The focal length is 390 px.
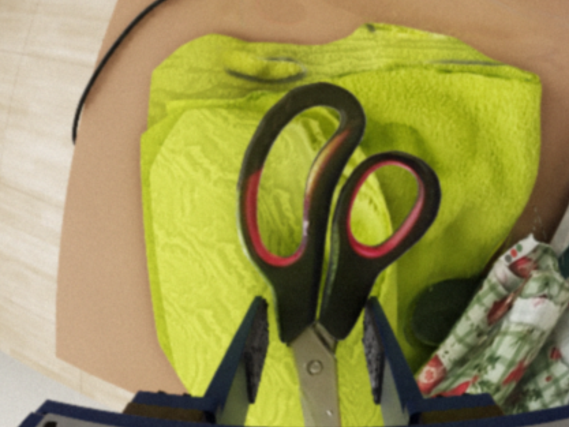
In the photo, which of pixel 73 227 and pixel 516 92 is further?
pixel 73 227

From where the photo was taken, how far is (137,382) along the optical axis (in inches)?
12.11

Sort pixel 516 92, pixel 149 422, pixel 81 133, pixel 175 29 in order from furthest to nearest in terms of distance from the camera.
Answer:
1. pixel 81 133
2. pixel 175 29
3. pixel 516 92
4. pixel 149 422

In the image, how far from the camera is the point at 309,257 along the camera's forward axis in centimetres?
16.8

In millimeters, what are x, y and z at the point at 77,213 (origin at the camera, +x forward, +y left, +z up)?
(279, 165, 3)

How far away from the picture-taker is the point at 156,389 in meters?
0.31

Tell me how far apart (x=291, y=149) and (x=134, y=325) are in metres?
0.20

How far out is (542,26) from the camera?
0.21 m

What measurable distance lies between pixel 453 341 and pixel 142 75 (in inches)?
10.91

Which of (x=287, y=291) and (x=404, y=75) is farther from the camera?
(x=404, y=75)

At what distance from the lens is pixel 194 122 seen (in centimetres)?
22.7

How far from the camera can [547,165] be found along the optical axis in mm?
235

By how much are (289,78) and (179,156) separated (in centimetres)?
8.3

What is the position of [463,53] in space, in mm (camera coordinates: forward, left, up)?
(224, -116, 110)

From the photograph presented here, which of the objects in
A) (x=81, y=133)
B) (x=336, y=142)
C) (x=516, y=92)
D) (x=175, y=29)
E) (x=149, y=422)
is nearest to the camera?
(x=149, y=422)

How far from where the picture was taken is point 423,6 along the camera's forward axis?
223 millimetres

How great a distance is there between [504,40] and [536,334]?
196 mm

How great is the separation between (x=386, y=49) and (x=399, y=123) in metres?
0.05

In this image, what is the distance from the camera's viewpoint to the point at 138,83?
0.832 feet

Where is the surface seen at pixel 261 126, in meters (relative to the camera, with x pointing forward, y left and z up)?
(0.157, 0.010, 0.036)

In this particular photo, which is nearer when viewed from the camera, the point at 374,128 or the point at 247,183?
the point at 247,183

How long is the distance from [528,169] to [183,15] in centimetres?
25.1

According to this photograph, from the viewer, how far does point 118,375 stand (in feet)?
1.01
